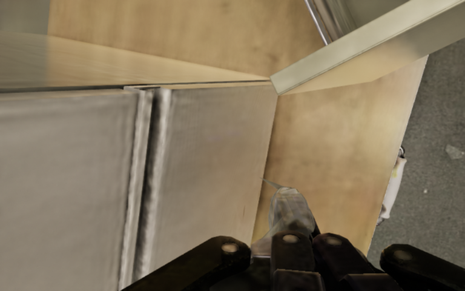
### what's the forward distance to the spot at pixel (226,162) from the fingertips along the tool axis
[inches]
11.2 inches

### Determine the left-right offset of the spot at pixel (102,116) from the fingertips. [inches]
3.9 inches to the left

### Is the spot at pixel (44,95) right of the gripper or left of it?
left

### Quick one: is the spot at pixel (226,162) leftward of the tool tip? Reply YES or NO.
YES

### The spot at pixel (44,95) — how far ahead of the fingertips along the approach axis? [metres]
0.082 metres

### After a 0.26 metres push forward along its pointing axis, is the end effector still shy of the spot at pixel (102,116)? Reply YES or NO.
NO

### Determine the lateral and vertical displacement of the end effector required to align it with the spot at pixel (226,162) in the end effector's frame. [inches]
0.6 inches to the left and 3.2 inches down

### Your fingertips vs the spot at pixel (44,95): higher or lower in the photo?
lower

